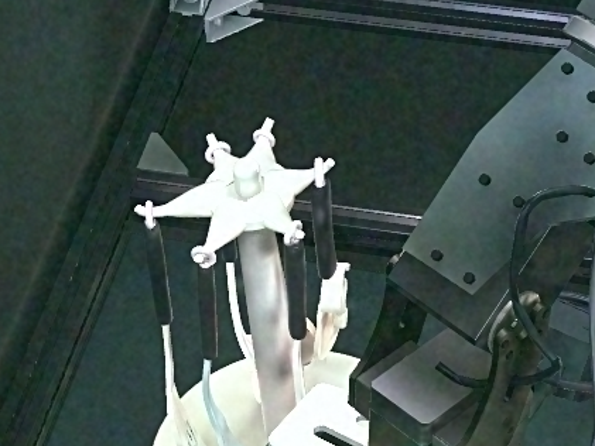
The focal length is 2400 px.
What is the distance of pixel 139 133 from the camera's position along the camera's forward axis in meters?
1.290

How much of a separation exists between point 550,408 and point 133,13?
0.321 meters

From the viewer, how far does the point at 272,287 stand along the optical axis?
3.393ft

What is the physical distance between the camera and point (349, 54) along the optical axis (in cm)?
134.5

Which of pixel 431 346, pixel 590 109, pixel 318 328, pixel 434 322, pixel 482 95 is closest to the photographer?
pixel 590 109

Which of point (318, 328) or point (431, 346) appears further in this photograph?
point (318, 328)

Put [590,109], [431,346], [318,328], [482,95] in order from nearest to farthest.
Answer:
[590,109] < [431,346] < [318,328] < [482,95]

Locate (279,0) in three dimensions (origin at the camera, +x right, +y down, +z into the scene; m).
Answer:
(-0.010, -0.126, 1.355)

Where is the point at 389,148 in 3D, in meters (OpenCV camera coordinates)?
(0.050, -0.040, 1.291)

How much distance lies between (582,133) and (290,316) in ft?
0.720

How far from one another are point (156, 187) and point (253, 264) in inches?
9.64

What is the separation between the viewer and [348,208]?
4.051ft

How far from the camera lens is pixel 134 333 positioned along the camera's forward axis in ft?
3.962

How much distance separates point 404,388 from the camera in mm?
879

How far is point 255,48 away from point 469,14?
123mm

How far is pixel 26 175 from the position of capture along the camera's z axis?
3.786ft

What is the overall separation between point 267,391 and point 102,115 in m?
0.241

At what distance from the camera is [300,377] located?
1044 mm

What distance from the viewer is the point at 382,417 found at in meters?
0.884

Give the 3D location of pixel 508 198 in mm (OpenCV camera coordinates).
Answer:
(75, -9, 848)

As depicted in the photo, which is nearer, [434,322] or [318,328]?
[318,328]

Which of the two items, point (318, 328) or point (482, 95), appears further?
point (482, 95)

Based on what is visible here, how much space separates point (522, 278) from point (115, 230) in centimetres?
42.5
